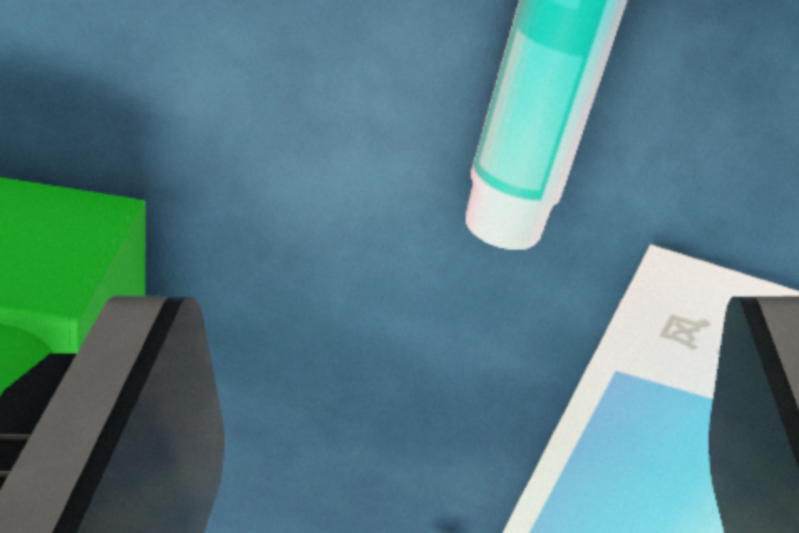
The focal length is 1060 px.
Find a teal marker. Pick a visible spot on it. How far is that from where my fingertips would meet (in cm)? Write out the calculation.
Where the fingertips would meet: pixel (463, 402), depth ≈ 9.8 cm
Teal marker: pixel (555, 93), depth ≈ 16.4 cm
Forward = object depth - fingertip depth = 16.4 - 9.8 = 6.6 cm
Right of the fingertips ≈ 1.2 cm
Down from the fingertips ≈ -3.9 cm
Total distance = sqrt(forward^2 + right^2 + down^2) = sqrt(6.6^2 + 1.2^2 + (-3.9)^2) = 7.8 cm
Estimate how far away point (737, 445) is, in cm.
9.3
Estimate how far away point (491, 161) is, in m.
0.174
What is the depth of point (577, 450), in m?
0.225
